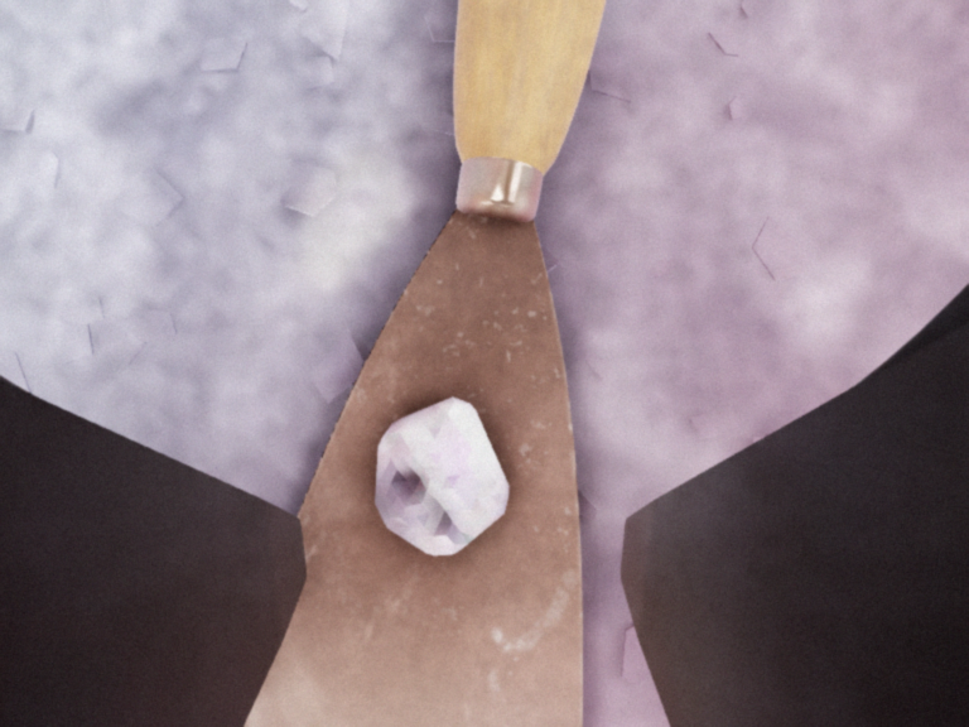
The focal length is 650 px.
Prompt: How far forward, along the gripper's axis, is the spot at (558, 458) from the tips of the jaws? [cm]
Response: approximately 2.5 centimeters

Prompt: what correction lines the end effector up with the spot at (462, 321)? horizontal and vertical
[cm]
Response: left 0.1 centimeters, then up 2.7 centimeters

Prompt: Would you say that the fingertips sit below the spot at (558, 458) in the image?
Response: yes

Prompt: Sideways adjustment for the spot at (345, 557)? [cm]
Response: left 2.4 centimeters

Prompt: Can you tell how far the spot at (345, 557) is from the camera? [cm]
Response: approximately 12.9 centimeters

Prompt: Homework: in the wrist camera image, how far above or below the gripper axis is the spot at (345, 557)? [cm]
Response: down 1.7 centimeters

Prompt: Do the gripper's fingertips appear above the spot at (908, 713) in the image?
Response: yes

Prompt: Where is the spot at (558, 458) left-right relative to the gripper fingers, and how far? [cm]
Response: right 1.8 centimeters

